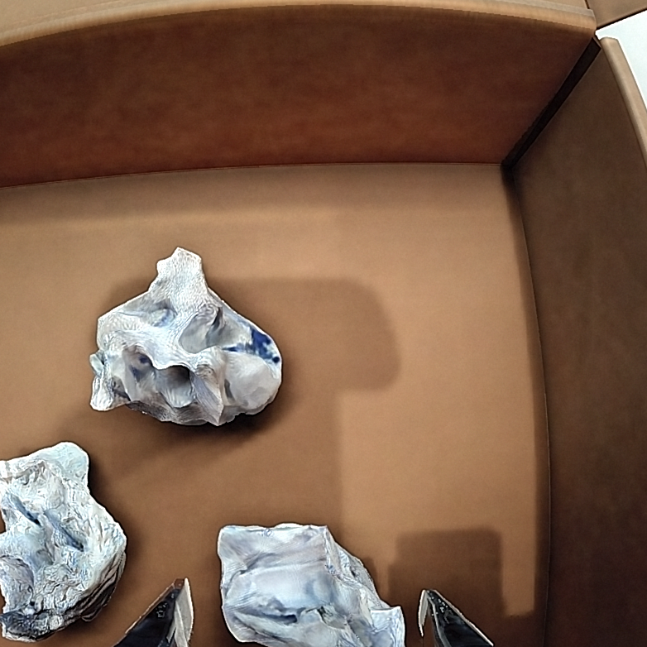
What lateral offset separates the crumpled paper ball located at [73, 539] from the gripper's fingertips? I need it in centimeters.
left: 5.6 cm

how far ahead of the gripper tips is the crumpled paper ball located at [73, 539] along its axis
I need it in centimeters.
0.6 cm

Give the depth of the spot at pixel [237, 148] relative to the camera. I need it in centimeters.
13.1 cm

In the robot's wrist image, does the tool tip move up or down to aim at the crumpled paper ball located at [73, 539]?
up

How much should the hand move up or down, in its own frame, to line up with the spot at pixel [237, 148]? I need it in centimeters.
up: 10.4 cm

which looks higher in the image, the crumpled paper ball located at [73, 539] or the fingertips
the crumpled paper ball located at [73, 539]

